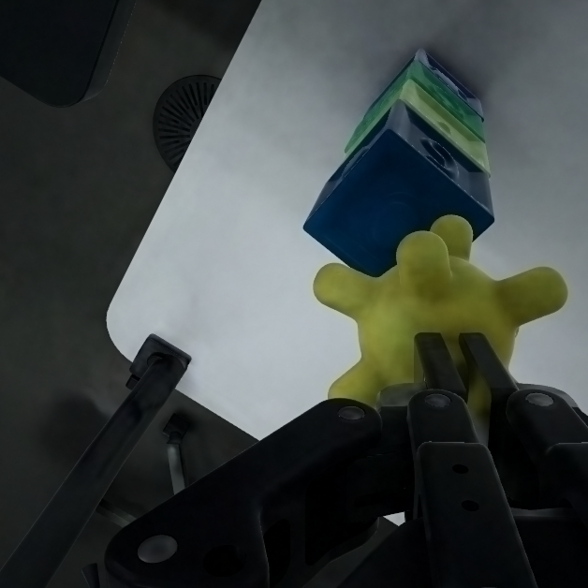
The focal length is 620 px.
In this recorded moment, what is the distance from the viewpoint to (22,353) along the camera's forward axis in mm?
1675

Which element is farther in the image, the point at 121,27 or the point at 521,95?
the point at 521,95

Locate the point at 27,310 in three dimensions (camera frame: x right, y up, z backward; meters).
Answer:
(-0.689, -0.042, -1.596)

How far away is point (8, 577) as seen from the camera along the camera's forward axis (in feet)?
1.224

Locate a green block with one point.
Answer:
[464,117]

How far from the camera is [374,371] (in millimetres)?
181

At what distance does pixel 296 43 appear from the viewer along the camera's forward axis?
1.382 ft

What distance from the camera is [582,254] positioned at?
0.447m

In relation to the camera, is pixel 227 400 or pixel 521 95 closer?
pixel 521 95

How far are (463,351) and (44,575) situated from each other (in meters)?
0.342

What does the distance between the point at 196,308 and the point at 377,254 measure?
32.2cm

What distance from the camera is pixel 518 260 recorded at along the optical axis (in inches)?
18.12

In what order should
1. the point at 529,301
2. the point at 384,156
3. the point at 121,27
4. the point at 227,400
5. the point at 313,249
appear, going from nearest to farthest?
the point at 529,301
the point at 384,156
the point at 121,27
the point at 313,249
the point at 227,400

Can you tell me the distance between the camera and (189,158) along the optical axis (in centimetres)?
48.0

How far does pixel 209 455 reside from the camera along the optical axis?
1.704 metres

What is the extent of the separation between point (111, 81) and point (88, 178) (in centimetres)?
22.8

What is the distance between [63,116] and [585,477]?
138.6cm

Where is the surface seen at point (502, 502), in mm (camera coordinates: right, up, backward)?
(29, -29, -87)
